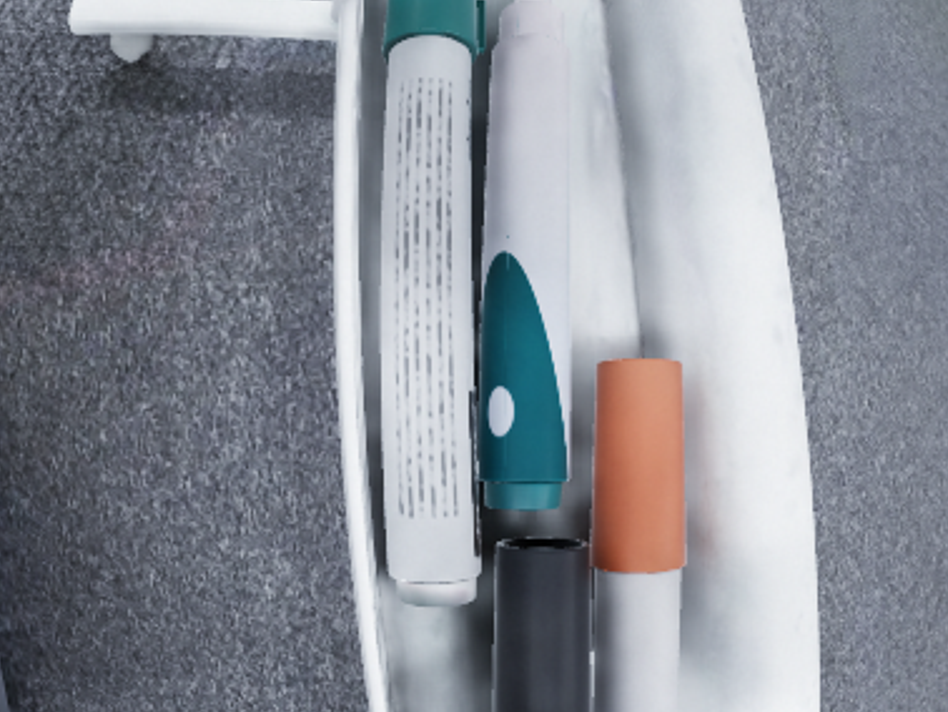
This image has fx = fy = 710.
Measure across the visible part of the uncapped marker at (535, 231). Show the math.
Actual size ≈ 1.7 cm
Edge pixels: (484, 231), (571, 232)
Apparent size = √((571 - 484)² + (232 - 231)²) = 87 px
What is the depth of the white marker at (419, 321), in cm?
12.8
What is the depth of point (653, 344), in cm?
16.5
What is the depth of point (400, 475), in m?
0.117
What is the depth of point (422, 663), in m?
0.125
